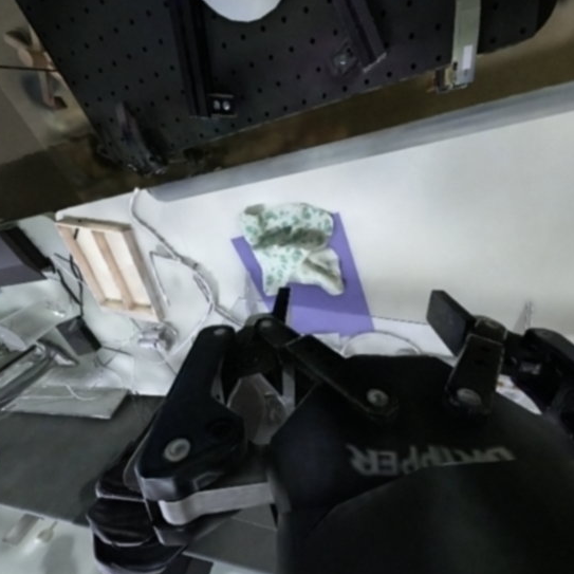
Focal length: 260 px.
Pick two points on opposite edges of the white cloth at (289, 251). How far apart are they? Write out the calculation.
True size ≈ 17.7 cm
Edge pixels: (282, 206), (295, 282)
Size in the image = sqrt((295 - 282)^2 + (282 - 206)^2) = 77 px
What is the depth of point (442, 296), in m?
0.15
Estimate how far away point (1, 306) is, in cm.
94.1
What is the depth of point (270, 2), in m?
0.30
